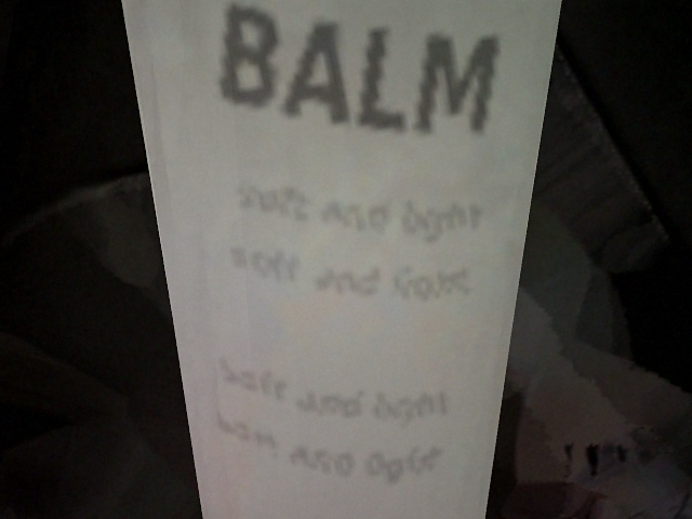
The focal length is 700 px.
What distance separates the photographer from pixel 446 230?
0.065 meters

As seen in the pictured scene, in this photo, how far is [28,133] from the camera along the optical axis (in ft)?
0.442

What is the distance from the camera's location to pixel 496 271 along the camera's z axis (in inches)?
2.69

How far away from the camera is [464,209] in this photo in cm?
6.5

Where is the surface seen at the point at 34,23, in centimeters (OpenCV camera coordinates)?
(-5.6, -4.3, 12.6)

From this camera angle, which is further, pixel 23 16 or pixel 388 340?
pixel 23 16

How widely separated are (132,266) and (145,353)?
2.1 cm

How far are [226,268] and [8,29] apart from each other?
0.288ft

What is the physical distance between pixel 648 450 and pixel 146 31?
5.96 inches

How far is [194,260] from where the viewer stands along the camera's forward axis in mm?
67

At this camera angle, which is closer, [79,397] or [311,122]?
[311,122]

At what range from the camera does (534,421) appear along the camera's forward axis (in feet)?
0.533

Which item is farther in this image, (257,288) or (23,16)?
(23,16)

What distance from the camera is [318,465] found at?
69 millimetres

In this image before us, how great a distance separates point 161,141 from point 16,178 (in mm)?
88

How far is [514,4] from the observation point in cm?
6.2

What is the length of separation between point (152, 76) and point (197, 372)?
0.029 meters

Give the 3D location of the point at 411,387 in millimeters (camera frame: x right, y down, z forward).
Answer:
(6, 12, 68)

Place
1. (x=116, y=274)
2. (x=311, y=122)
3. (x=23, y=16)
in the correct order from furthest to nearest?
1. (x=116, y=274)
2. (x=23, y=16)
3. (x=311, y=122)

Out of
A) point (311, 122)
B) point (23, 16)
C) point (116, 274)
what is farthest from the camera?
point (116, 274)

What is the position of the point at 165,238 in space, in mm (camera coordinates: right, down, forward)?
(-18, -2, 69)

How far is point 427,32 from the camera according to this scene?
61 millimetres
